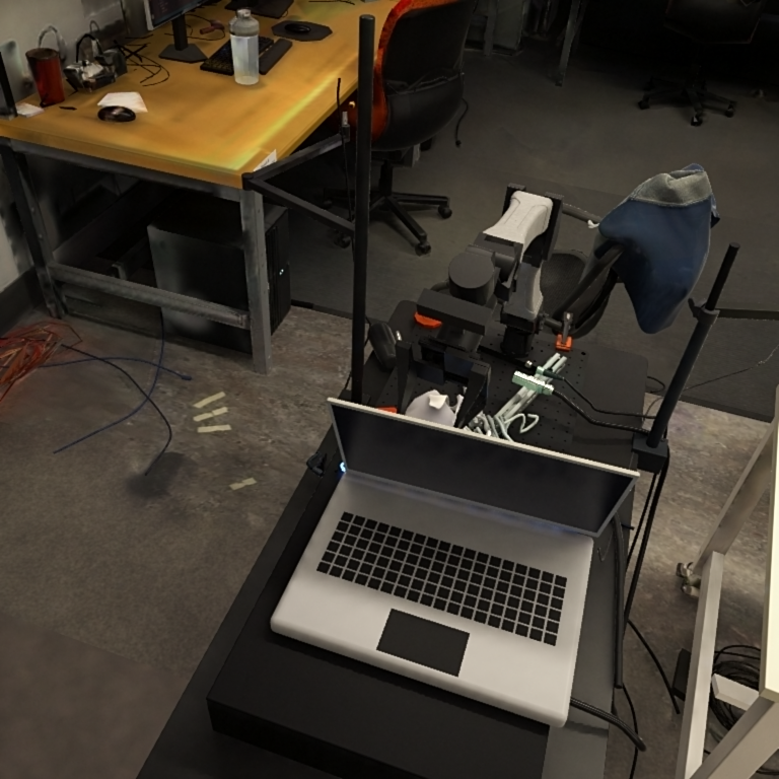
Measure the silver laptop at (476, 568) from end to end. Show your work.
Real size ≈ 39.5 cm
Edge pixels: (316, 528), (585, 596)
Apparent size = √((585 − 316)² + (596 − 528)²) = 277 px
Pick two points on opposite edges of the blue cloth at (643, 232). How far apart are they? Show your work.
Real size ≈ 25.4 cm
Edge pixels: (609, 212), (703, 267)
Apparent size = √((703 − 609)² + (267 − 212)²) = 109 px
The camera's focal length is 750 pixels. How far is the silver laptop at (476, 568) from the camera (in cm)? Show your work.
Distance from the camera = focal length × real size / apparent size = 750 × 39.5 / 277 = 106.9 cm
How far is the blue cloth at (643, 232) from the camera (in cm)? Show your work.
Distance from the camera = focal length × real size / apparent size = 750 × 25.4 / 109 = 174.8 cm
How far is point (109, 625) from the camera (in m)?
1.906
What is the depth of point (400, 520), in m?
1.129
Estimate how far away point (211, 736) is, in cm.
100.0
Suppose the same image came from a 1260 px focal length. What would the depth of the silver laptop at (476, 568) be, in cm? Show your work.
Distance from the camera = focal length × real size / apparent size = 1260 × 39.5 / 277 = 179.7 cm
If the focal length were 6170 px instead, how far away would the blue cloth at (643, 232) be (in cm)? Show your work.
Distance from the camera = focal length × real size / apparent size = 6170 × 25.4 / 109 = 1437.8 cm
